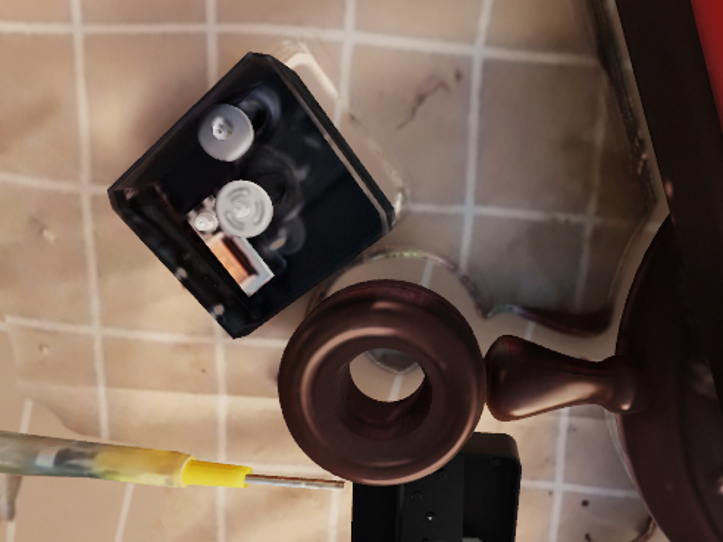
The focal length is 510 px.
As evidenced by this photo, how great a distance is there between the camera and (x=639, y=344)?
0.14 meters

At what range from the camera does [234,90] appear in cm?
15.5

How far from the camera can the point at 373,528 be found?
18.8cm

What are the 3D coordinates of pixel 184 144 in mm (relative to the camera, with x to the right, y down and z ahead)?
(-47, -36, 164)

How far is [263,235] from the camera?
0.562 ft

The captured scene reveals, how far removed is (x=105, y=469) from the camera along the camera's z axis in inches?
7.45

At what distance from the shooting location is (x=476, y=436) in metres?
0.17

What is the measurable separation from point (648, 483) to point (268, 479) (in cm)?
12.6

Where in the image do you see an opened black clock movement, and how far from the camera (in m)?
[266, 200], 0.154 m

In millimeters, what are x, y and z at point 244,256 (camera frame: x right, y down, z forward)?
(-32, -4, 166)

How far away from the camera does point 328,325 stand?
0.14m

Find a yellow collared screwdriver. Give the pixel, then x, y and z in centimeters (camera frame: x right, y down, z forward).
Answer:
(5, 459), at (-11.3, 6.4, 19.6)

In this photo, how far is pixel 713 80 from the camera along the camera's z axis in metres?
0.08
